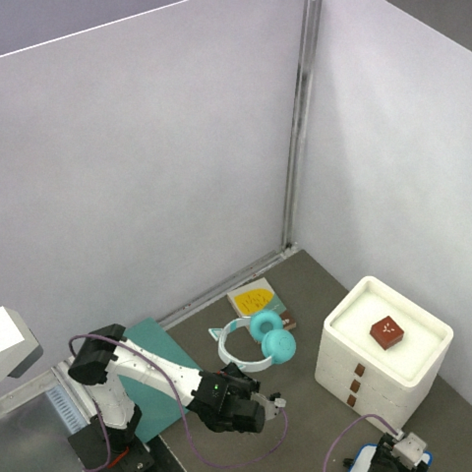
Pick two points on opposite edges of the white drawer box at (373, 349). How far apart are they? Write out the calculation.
Actual size ~ 33.2 cm
Opposite edges: (325, 318), (430, 387)
Size in pixels = sqrt((430 - 325)**2 + (387 - 318)**2) = 126 px
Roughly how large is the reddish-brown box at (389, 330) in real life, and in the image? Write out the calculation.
Actual size ~ 6.7 cm
Opposite edges: (376, 342), (397, 323)
Size in pixels = sqrt((397 - 376)**2 + (342 - 323)**2) = 28 px
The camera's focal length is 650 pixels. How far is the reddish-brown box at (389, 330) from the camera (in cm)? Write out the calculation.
Depth = focal length * actual size / size in pixels = 650 * 6.7 / 28 = 155.5 cm
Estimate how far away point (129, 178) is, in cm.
150.6
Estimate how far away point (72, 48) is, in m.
1.206
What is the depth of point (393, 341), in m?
1.572
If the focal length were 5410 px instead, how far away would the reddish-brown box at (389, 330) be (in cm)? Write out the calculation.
Depth = focal length * actual size / size in pixels = 5410 * 6.7 / 28 = 1294.5 cm
